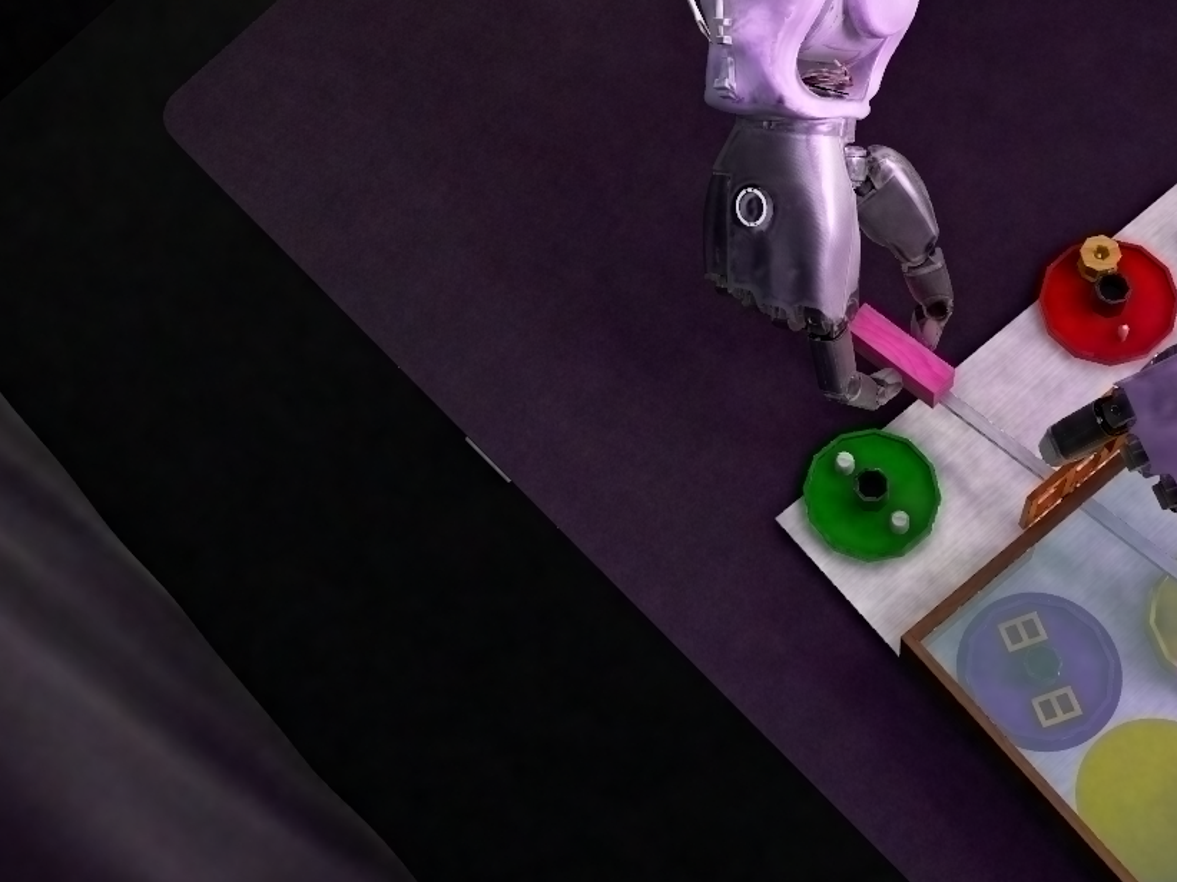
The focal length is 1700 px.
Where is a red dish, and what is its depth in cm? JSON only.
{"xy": [1106, 312], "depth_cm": 96.7}
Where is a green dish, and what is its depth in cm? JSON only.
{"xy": [859, 494], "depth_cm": 94.4}
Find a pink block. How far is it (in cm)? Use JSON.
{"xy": [901, 350], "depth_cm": 93.4}
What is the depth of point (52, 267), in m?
1.993
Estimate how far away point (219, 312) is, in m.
1.926
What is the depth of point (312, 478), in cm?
182.9
